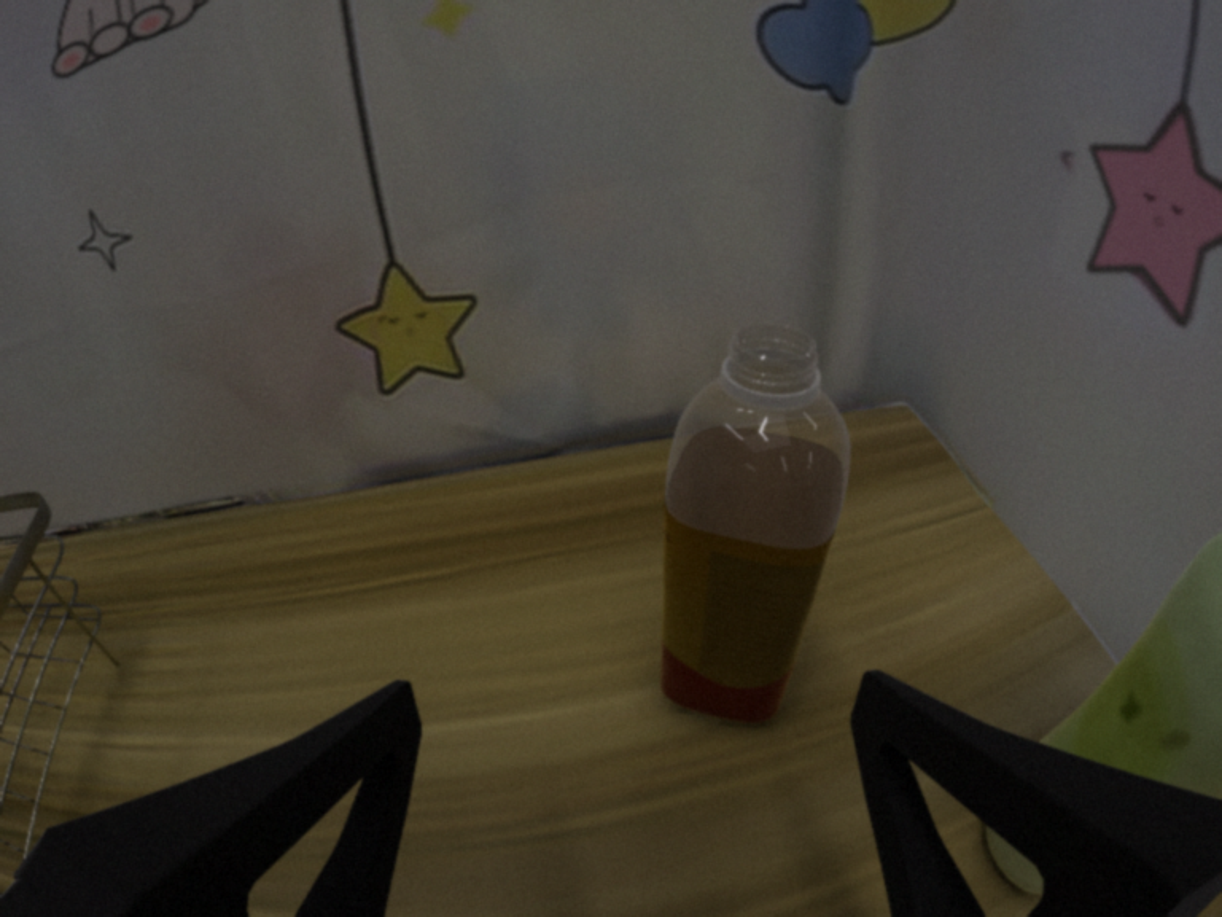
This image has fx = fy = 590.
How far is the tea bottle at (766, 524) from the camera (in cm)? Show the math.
Actual size ~ 5.2 cm
Edge pixels: (665, 499), (831, 541)
Size in pixels = sqrt((831 - 665)**2 + (541 - 499)**2) = 171 px
Distance = focal length * actual size / size in pixels = 590 * 5.2 / 171 = 17.9 cm
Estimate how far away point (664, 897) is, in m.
0.181
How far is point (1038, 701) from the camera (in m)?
0.223
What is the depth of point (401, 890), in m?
0.182
